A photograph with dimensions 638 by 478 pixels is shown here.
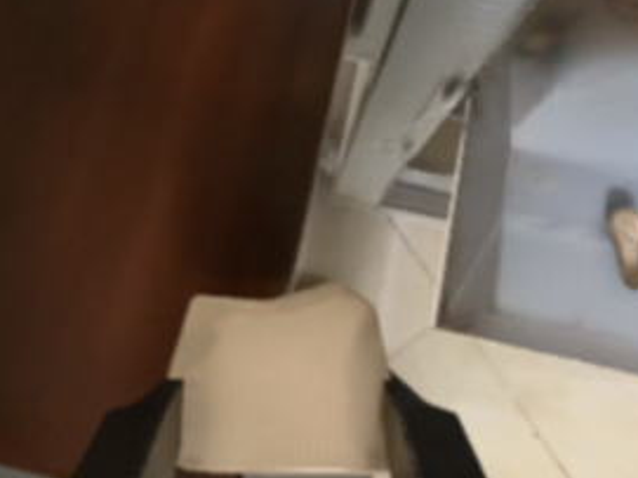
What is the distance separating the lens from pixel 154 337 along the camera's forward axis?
201mm

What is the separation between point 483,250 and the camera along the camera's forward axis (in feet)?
1.734

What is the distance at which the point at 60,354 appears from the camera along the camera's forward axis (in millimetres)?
199

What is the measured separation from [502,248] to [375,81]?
0.218 meters

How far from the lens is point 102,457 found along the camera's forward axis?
106 mm

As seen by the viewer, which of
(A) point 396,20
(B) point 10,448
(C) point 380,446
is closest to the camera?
(C) point 380,446

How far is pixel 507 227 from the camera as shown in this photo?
571mm

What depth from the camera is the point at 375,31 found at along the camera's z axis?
39.7 centimetres

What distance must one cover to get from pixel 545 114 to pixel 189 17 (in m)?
0.450

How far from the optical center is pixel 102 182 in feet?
0.683

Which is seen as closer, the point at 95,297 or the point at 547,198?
the point at 95,297

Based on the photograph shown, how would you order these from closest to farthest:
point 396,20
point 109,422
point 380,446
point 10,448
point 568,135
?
point 109,422 → point 380,446 → point 10,448 → point 396,20 → point 568,135

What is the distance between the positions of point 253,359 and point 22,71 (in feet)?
0.521

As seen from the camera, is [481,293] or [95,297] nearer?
[95,297]

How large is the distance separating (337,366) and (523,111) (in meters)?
0.500

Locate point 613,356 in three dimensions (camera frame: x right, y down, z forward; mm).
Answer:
(246, 98, 478)

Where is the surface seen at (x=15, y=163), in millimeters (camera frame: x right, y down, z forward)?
(-118, -29, 208)

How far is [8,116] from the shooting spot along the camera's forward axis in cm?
21.0

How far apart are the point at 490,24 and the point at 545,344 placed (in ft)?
0.852

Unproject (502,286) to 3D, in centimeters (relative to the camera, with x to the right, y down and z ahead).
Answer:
(18.3, 4.6, 56.2)

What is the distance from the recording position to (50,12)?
21.7cm

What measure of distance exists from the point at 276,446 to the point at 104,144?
13.6 centimetres

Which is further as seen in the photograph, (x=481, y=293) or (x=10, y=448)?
(x=481, y=293)
